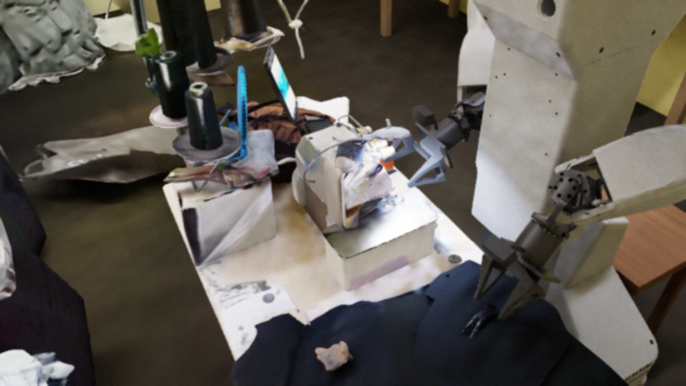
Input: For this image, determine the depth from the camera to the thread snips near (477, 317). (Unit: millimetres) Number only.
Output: 824
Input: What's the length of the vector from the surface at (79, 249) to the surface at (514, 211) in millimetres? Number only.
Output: 1796
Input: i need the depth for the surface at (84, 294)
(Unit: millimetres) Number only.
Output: 1926
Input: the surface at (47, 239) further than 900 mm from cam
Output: Yes.
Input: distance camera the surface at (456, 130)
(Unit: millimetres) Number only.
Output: 1056
